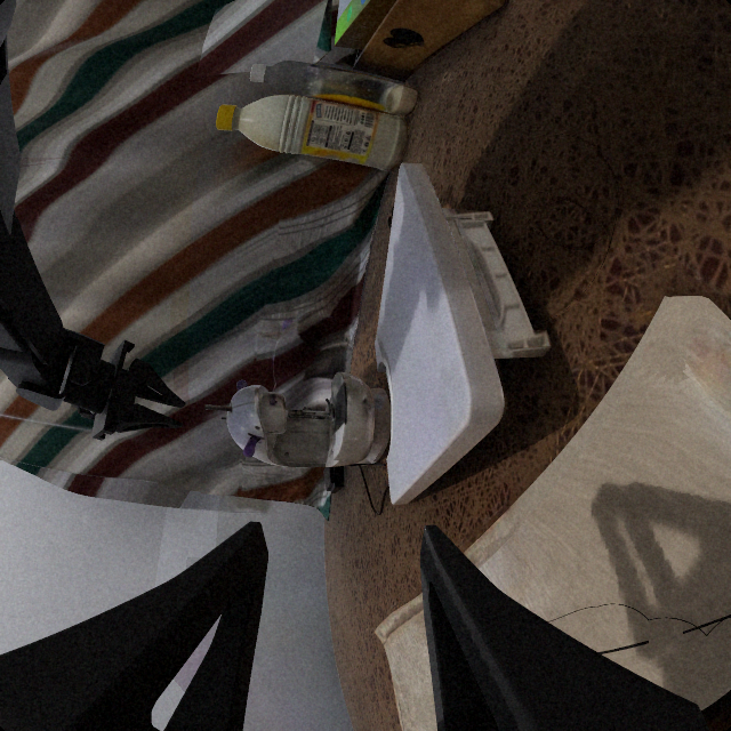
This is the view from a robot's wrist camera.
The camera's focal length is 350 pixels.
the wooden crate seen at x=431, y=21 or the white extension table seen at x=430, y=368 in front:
the white extension table
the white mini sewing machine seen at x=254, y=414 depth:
0.344 meters
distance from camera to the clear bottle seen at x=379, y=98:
0.367 meters
